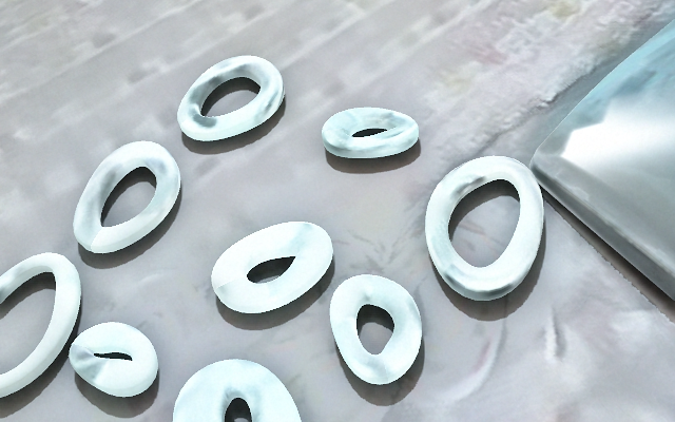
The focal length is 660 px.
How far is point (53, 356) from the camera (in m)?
0.21
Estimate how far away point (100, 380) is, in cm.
19.8
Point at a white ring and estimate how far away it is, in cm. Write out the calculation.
Pixel: (91, 213)
Edges: (80, 243), (169, 153)
Size in pixels = sqrt((169 - 80)**2 + (243 - 153)**2) = 127 px
Physical size ~ 4.4 cm
Distance from the camera = focal length * physical size / size in pixels = 660 * 4.4 / 127 = 22.9 cm
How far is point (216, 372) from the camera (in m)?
0.20
